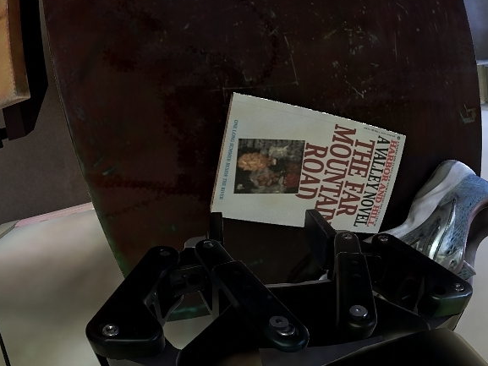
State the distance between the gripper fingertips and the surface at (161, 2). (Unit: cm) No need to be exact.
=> Distance is 20 cm.
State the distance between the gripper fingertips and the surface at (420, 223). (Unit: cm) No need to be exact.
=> Distance is 19 cm.
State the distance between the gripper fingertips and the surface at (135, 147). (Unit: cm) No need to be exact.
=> Distance is 13 cm.
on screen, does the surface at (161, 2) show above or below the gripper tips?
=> In the shot, the surface at (161, 2) is above the gripper tips.
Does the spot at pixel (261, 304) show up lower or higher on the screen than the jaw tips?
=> In the image, the spot at pixel (261, 304) appears lower than the jaw tips.
